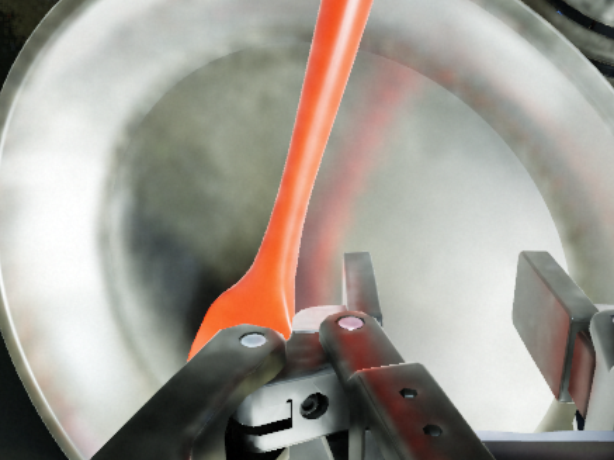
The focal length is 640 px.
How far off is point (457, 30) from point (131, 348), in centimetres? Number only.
24.4
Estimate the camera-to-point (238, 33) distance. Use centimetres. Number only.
26.7
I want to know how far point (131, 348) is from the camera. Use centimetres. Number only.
35.6
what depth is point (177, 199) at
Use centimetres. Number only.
31.0
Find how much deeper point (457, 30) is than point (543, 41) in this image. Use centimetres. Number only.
3.4
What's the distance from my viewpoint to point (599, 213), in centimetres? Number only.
22.4
